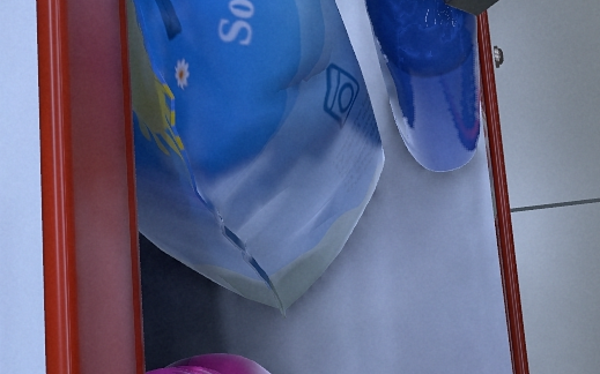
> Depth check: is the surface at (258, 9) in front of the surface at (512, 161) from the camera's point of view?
Yes
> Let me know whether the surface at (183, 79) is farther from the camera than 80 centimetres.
No
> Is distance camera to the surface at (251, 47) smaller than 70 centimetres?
Yes
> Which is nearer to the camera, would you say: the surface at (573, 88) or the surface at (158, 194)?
The surface at (158, 194)
